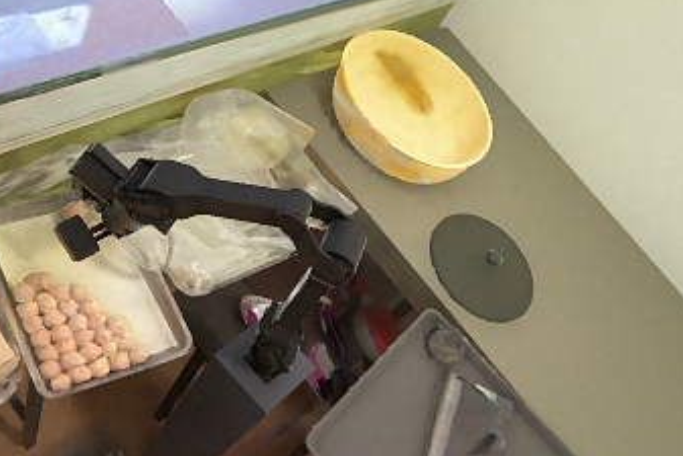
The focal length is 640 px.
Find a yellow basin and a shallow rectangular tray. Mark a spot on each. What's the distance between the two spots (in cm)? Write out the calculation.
Yellow basin: pixel (382, 69), depth ≈ 159.2 cm
Shallow rectangular tray: pixel (183, 347), depth ≈ 106.8 cm
Offset across the image ≈ 76.2 cm
Depth offset = 159.2 - 106.8 = 52.4 cm
Straight-line distance = sqrt(offset across the image^2 + depth offset^2) = sqrt(76.2^2 + 52.4^2) = 92.5 cm
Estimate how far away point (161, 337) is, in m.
1.081
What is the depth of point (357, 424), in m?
1.130
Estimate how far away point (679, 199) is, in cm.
164.0
